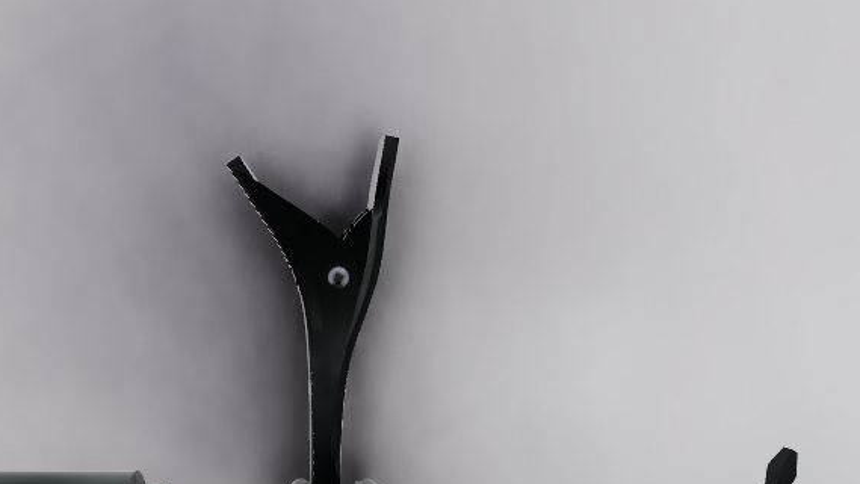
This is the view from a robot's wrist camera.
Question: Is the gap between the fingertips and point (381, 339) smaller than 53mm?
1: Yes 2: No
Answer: 1: Yes

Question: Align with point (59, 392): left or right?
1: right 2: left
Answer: 2: left

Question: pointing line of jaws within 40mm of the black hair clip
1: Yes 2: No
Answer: 1: Yes

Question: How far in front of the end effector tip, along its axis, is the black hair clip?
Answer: 10mm

